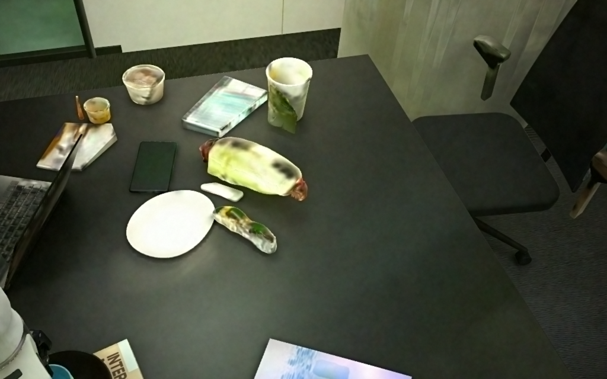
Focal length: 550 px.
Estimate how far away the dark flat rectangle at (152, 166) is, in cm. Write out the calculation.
Actual size: about 9.9 cm
Endpoints: (135, 163), (172, 170)
Size in pixels = sqrt((172 - 135)^2 + (170 - 163)^2) = 38 px
Depth = focal length * actual size / size in pixels = 550 * 9.9 / 38 = 143.3 cm
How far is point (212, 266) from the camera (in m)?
1.219
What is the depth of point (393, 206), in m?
1.370
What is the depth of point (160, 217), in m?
1.295
